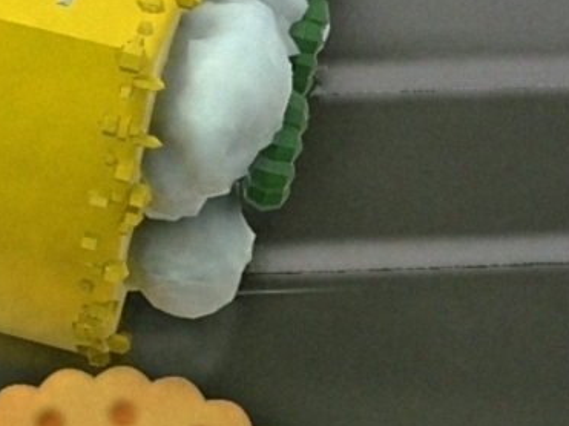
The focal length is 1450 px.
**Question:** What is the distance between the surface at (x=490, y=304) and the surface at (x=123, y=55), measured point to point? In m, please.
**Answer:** 0.063 m

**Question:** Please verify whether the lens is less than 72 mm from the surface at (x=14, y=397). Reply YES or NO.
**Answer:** NO

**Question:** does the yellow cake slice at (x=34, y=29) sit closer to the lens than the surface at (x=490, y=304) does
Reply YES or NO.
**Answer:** YES

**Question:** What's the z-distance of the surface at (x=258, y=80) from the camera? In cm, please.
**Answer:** 13.2 cm

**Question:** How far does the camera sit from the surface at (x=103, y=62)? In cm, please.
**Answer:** 12.3 cm

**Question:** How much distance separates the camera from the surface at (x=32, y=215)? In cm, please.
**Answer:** 13.4 cm

